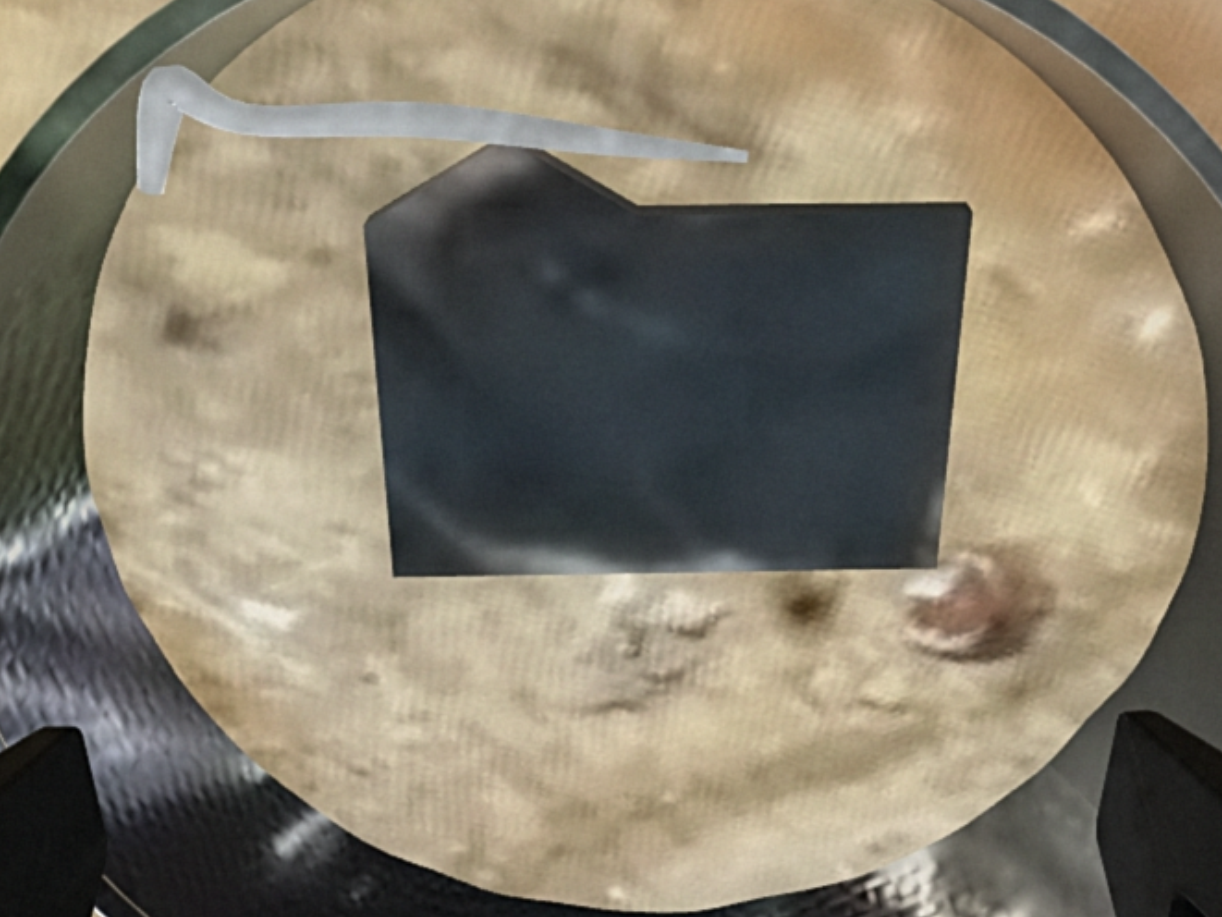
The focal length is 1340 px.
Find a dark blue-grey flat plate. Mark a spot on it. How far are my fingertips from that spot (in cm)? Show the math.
Where the fingertips would meet: at (610, 774), depth ~ 11.3 cm
Dark blue-grey flat plate: at (557, 444), depth ~ 16.9 cm
Forward = object depth - fingertip depth = 16.9 - 11.3 = 5.6 cm
Right of the fingertips ~ -1.0 cm
Down from the fingertips ~ -2.4 cm
Total distance = sqrt(forward**2 + right**2 + down**2) = sqrt(5.6**2 + (-1.0)**2 + (-2.4)**2) = 6.2 cm
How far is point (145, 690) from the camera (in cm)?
19.2
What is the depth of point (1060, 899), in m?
0.198
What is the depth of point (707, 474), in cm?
17.1
